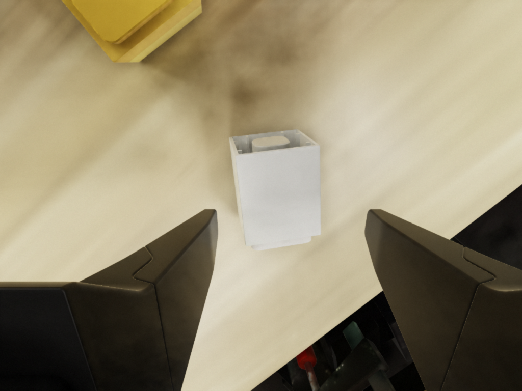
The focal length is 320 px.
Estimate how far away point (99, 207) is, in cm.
14.8
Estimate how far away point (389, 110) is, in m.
0.15
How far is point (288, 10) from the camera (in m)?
0.13
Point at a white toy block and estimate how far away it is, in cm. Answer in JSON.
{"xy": [269, 188], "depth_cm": 12.3}
